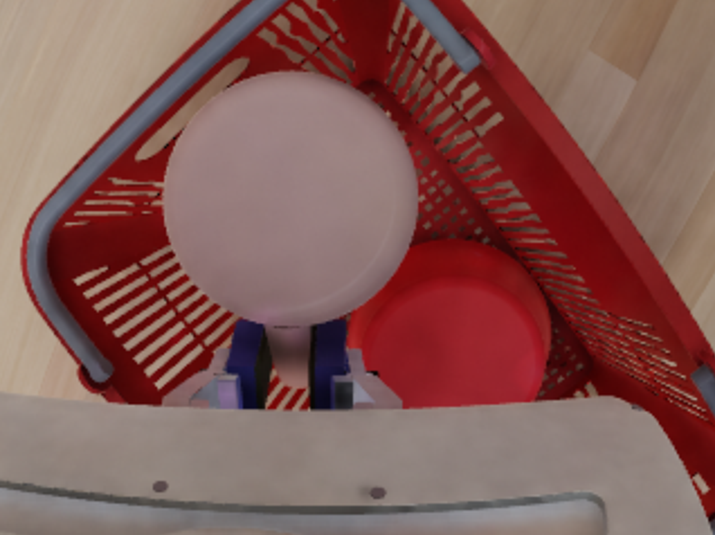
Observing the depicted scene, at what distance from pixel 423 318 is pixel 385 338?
0.072 feet

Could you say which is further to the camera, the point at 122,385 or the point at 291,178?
the point at 122,385

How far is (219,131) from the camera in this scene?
17.7 centimetres

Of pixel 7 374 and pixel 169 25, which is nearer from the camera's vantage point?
pixel 169 25

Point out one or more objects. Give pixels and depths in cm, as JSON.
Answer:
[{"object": "red basket", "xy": [637, 284], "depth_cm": 20.6}, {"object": "pink mug", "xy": [279, 156], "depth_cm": 17.8}]

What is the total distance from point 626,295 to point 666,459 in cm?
10.7

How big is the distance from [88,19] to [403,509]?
35.4 cm

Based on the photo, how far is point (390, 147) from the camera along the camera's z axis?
179 mm

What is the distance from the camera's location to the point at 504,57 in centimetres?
18.8

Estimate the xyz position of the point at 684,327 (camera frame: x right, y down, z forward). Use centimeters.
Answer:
(11.7, 2.3, 19.9)

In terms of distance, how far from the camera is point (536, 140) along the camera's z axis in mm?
199

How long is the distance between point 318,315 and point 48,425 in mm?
83

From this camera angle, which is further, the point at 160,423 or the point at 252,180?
the point at 252,180

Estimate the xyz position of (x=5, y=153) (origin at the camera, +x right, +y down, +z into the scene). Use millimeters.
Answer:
(-241, -75, 369)

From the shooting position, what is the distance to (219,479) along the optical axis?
4.92 inches

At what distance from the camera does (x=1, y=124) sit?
1.199 feet

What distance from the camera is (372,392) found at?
175 millimetres

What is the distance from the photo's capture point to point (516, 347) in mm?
301
